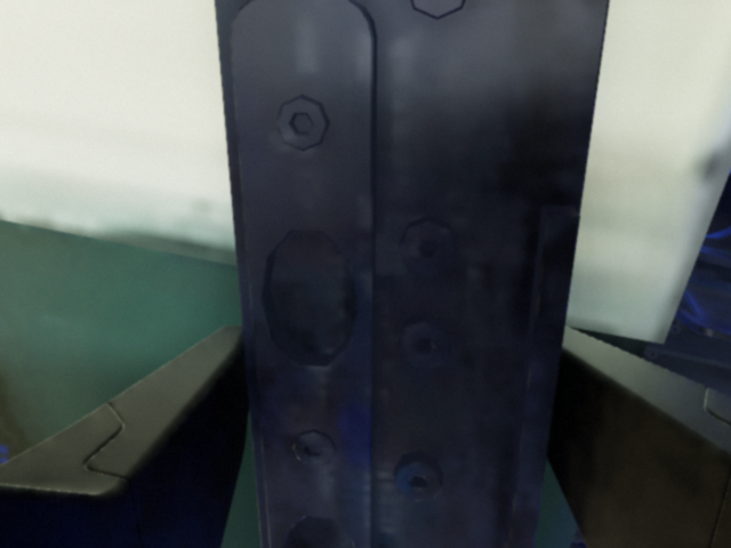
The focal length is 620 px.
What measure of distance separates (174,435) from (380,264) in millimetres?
37

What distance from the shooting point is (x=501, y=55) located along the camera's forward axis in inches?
3.05

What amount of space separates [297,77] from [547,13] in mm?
31

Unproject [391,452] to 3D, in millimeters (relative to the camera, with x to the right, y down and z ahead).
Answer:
(4, 29, 103)

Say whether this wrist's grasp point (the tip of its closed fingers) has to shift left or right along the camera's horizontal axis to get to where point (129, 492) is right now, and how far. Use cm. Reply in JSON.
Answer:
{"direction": "left", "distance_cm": 2.5}

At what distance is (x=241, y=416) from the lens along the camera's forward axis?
98 mm

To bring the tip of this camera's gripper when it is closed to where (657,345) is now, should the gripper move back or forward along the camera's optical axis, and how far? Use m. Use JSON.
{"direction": "forward", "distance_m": 0.271}

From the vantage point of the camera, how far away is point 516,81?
78 mm

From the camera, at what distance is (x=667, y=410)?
0.237 ft

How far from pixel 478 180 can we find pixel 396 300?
0.021 m

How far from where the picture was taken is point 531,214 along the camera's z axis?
0.278 feet

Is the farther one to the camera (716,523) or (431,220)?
(431,220)

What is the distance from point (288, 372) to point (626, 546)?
51 millimetres

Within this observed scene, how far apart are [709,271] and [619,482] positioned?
24.1 cm

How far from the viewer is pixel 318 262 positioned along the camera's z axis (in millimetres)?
91

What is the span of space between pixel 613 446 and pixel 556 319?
0.058 feet

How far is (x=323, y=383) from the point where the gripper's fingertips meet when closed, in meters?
0.020

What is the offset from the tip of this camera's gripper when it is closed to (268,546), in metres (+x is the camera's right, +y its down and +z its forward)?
(-0.021, 0.037, 0.003)

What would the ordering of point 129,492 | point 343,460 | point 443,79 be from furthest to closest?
1. point 343,460
2. point 443,79
3. point 129,492

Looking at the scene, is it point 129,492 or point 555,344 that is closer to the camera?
point 129,492

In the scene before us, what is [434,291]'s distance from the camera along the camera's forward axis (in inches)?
3.57

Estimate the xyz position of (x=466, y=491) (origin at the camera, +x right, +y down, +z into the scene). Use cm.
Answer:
(1.7, 3.6, 10.4)

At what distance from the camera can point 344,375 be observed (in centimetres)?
9.4

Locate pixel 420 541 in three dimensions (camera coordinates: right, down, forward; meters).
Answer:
(0.010, 0.047, 0.109)

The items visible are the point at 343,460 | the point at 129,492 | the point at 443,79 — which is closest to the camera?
the point at 129,492

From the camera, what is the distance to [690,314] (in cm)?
21.2

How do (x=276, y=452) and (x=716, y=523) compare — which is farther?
(x=276, y=452)
